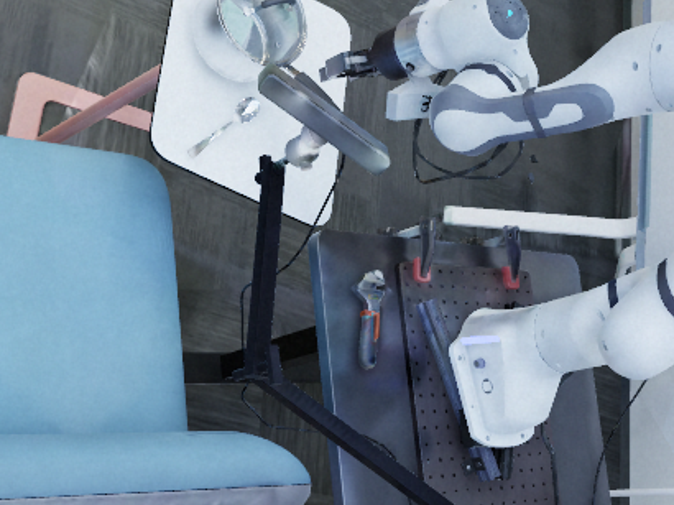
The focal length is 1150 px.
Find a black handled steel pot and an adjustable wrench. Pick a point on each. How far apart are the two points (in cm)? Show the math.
Black handled steel pot: at (219, 46), depth: about 182.2 cm
Adjustable wrench: at (372, 303), depth: about 178.3 cm
Gap across the image: about 47.0 cm
Depth gap = 182.2 - 178.3 = 3.9 cm
Total distance = sqrt(gap across the image^2 + depth gap^2) = sqrt(47.0^2 + 3.9^2) = 47.2 cm
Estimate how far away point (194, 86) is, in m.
1.86
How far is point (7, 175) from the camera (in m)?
1.83
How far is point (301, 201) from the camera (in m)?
1.94
